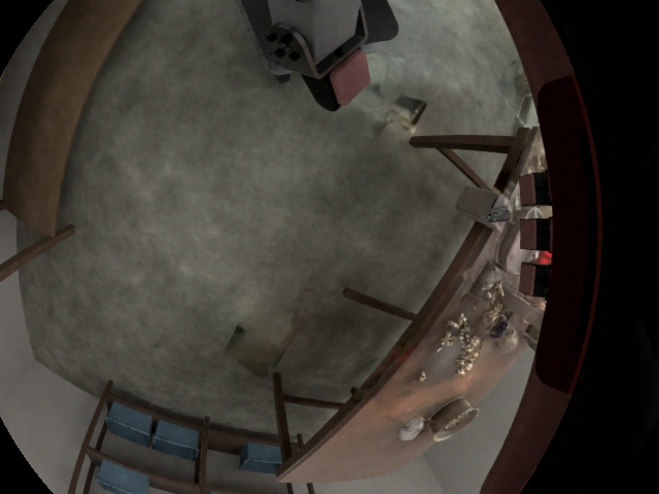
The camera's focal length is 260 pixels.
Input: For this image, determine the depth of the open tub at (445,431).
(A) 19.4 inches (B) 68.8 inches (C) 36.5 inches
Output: C
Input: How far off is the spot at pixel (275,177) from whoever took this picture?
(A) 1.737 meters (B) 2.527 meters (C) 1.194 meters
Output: C
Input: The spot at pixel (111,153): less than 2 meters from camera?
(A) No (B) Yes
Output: B
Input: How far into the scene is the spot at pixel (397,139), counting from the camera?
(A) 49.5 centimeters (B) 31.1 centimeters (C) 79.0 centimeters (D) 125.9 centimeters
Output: D
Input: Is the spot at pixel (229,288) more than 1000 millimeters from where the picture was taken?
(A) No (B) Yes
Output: B
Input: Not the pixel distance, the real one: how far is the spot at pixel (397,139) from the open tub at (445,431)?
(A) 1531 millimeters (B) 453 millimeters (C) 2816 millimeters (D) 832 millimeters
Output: A
